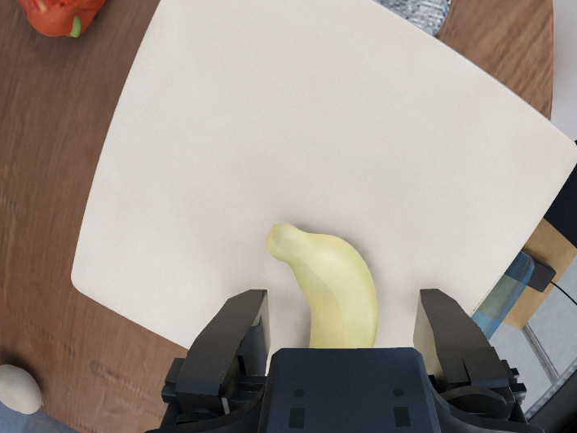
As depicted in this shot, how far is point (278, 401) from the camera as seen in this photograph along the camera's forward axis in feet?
0.210

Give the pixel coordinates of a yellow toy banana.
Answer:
[328, 258]

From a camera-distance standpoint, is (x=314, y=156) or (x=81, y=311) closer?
(x=314, y=156)

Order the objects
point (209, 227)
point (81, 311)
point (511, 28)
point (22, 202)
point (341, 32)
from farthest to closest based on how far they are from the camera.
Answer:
point (81, 311)
point (22, 202)
point (511, 28)
point (209, 227)
point (341, 32)

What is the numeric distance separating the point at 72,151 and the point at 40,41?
0.076 m

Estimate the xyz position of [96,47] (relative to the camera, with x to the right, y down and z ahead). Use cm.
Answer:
(-11.9, -10.1, 22.7)

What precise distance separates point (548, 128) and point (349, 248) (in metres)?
0.079

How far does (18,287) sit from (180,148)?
0.872 ft

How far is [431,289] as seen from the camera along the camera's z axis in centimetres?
13.6

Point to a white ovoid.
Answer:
[22, 390]

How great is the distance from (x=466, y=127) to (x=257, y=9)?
0.248 ft

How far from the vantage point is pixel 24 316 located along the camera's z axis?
0.315m

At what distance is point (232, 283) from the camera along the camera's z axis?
0.155 m

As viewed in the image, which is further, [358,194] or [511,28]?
[511,28]

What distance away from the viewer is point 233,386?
106mm

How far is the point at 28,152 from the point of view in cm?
25.8

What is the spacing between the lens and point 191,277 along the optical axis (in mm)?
156

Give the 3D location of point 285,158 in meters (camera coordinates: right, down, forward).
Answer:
(-0.001, -0.019, 0.136)

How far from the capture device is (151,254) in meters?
0.155
